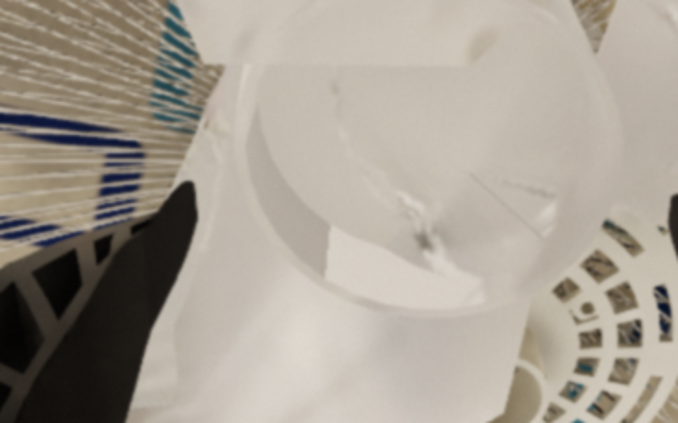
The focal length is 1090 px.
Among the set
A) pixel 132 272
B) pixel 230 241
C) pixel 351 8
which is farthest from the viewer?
pixel 230 241

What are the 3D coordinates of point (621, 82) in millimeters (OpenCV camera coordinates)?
(52, -24, 196)

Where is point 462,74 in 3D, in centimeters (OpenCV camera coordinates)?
(2.3, -2.6, 20.1)

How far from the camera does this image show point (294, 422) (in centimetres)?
24.7

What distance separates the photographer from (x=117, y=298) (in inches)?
6.05

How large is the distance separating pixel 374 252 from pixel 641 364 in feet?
0.34

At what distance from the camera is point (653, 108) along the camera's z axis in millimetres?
200

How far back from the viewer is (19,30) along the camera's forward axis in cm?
29.1

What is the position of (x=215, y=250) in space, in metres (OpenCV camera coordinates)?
(-0.028, 0.009, 0.246)

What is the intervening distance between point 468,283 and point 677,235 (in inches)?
1.76

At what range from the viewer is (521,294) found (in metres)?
0.20

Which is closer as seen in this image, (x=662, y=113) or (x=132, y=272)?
(x=132, y=272)

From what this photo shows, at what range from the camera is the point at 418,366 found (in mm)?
219

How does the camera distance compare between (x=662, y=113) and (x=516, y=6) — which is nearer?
(x=516, y=6)

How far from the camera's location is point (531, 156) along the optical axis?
0.21 meters

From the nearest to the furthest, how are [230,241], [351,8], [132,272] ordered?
[132,272] < [351,8] < [230,241]

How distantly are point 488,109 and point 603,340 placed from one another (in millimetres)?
99

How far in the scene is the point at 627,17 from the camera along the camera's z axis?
18.8cm

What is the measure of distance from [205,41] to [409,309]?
0.209ft

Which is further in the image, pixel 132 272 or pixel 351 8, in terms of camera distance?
pixel 351 8

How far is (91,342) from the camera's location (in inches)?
5.62

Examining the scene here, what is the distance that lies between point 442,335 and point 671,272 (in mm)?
82

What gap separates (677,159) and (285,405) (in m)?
0.10
